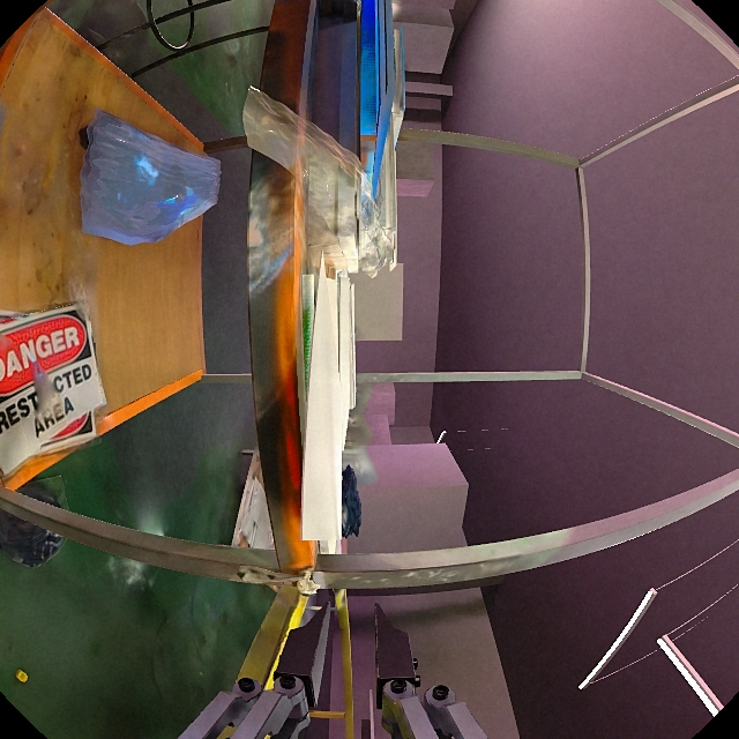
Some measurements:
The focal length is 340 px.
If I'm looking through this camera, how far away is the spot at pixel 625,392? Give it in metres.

1.003 metres

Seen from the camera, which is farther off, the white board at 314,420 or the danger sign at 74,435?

the danger sign

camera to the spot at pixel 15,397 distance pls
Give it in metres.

0.378 metres

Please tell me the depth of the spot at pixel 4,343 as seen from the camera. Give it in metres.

0.349 metres

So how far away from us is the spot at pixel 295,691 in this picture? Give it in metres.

0.069 metres

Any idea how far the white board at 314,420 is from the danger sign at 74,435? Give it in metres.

0.694 metres

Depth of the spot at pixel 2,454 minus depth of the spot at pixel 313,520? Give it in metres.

0.097 metres

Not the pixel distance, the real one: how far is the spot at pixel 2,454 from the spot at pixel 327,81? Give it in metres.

0.769 metres

